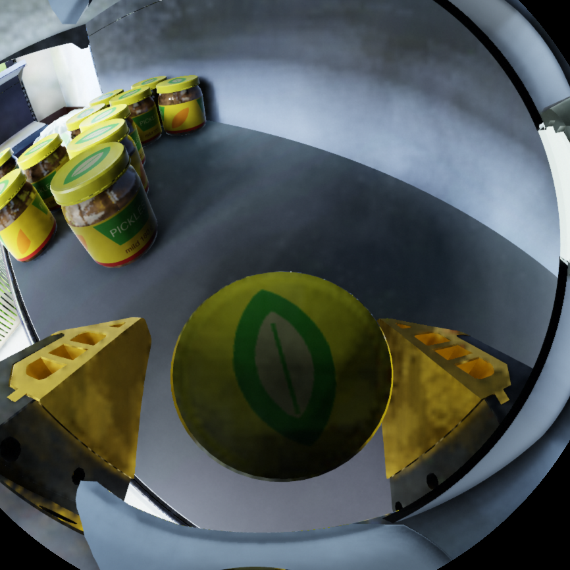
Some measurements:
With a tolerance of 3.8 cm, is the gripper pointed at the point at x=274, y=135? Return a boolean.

False

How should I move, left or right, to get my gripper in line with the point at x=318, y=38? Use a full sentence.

Aligning the TCP with the point at x=318, y=38 requires a shift to the right.

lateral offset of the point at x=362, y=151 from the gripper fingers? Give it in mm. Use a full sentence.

For the fingers to line up with the point at x=362, y=151, the hand should shift 120 mm right.

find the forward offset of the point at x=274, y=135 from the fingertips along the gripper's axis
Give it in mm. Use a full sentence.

The approach depth from the fingertips to the point at x=274, y=135 is about 285 mm.

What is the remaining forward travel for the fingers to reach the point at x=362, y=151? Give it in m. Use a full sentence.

Along where the gripper points, the separation between its tips and the point at x=362, y=151 is 0.217 m.

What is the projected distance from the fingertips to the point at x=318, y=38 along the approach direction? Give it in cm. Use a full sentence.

The approach depth from the fingertips to the point at x=318, y=38 is about 20.3 cm.

